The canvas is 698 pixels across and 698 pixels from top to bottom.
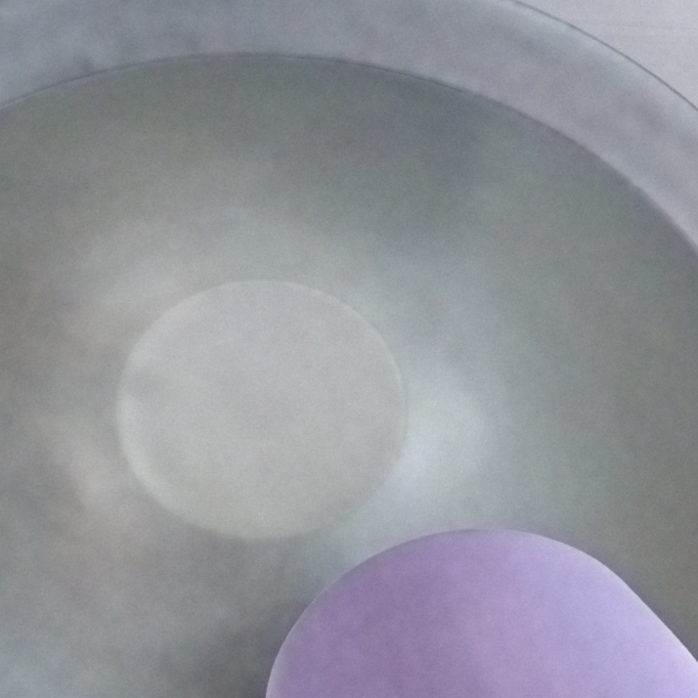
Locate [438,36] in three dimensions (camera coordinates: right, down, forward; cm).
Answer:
(1.0, -3.4, 15.8)

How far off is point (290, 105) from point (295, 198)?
26 millimetres

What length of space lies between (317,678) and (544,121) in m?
0.068

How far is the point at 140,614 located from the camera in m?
0.246

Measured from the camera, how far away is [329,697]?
0.128 meters

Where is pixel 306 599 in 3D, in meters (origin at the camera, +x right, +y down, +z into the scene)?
(-0.007, 0.044, 0.250)

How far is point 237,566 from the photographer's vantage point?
0.250 m

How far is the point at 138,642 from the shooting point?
0.804ft

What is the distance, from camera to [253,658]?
0.249 meters

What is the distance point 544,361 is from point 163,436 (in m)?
0.064

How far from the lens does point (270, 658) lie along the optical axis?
0.249 metres

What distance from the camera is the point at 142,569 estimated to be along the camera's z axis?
246 millimetres

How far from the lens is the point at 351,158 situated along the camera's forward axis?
0.209 metres

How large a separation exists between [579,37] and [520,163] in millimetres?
35

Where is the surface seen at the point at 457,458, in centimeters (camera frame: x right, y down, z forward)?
(1.8, 1.8, 24.2)

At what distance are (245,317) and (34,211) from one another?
42 millimetres

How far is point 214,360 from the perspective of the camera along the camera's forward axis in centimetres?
23.5
